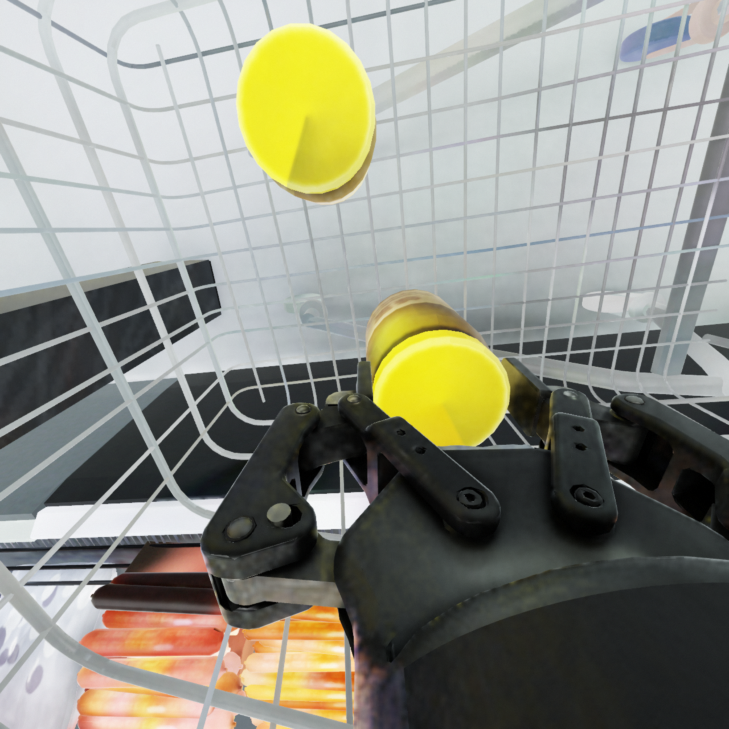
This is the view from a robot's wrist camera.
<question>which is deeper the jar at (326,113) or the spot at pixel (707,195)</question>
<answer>The spot at pixel (707,195)</answer>
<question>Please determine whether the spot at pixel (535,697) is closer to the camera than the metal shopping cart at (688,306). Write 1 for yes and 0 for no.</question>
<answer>1</answer>
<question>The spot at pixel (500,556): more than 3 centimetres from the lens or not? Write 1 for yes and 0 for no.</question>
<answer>1</answer>
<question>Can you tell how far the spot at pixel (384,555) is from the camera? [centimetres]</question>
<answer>Roughly 6.5 centimetres</answer>
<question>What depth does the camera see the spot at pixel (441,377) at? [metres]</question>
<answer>Roughly 0.146 metres</answer>
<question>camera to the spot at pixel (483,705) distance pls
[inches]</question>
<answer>Roughly 1.2 inches</answer>
